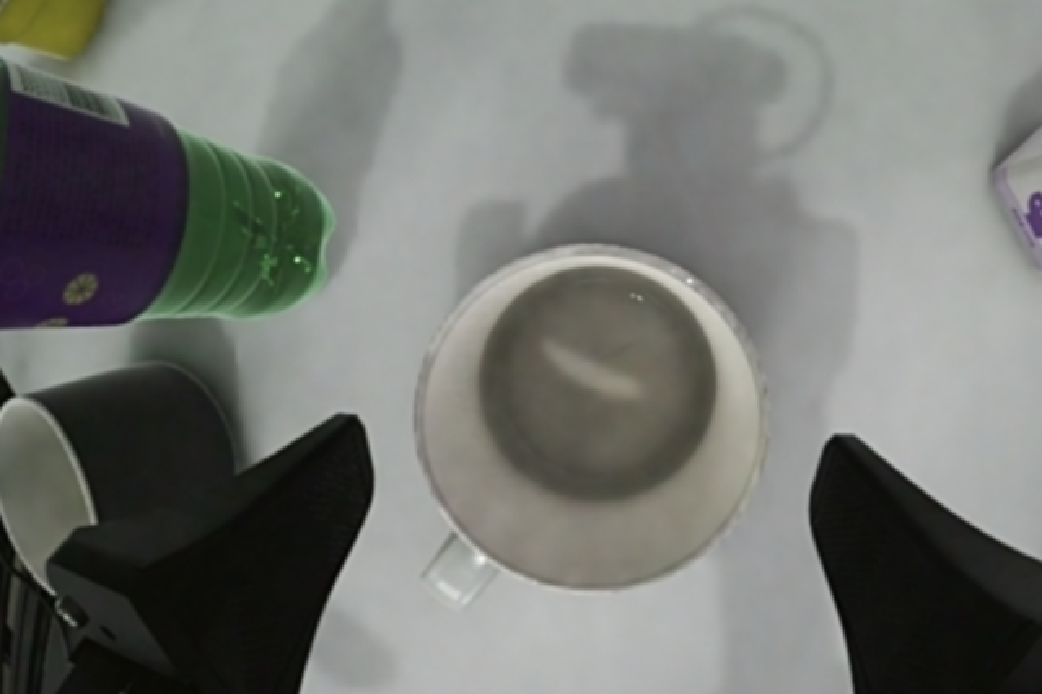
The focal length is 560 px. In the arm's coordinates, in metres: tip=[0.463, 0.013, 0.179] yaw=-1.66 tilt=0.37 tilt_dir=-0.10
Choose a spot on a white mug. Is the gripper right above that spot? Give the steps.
White mug: at (591, 448)
Going straight down, the gripper lands at: (599, 397)
Gap right in the image ≈ -0.002 m
Gap up in the image ≈ -0.020 m
Image right, in the arm's axes = (cos(yaw), sin(yaw)) = (cos(-1.66), sin(-1.66)) = (-0.089, -0.996)
Image up, in the arm's axes = (-sin(yaw), cos(yaw)) = (0.996, -0.089)
Move = gap right × image right + gap up × image up = -0.002 × (-0.089, -0.996) + (-0.020) × (0.996, -0.089) = (-0.020, 0.004) m
Goal = tip + move = (0.463, 0.013) + (-0.020, 0.004) = (0.443, 0.017) m
Length of the move = √((-0.020)² + 0.004²) = 0.02040 m
Lined up (within 0.02 m)? 0.02040 ≥ 0.02, so no
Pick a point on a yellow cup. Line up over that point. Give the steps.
Yellow cup: at (57, 30)
Going straight down, the gripper lands at: (599, 397)
Gap right in the image ≈ -0.317 m
Gap up in the image ≈ 0.192 m
Image right, in the arm's axes = (cos(yaw), sin(yaw)) = (cos(-1.66), sin(-1.66)) = (-0.089, -0.996)
Image up, in the arm's axes = (-sin(yaw), cos(yaw)) = (0.996, -0.089)
Move = gap right × image right + gap up × image up = -0.317 × (-0.089, -0.996) + 0.192 × (0.996, -0.089) = (0.219, 0.299) m
Goal = tip + move = (0.463, 0.013) + (0.219, 0.299) = (0.682, 0.312) m
Length of the move = √(0.219² + 0.299²) = 0.371 m
Lined up before the move (within 0.02 m)? 0.371 ≥ 0.02, so no
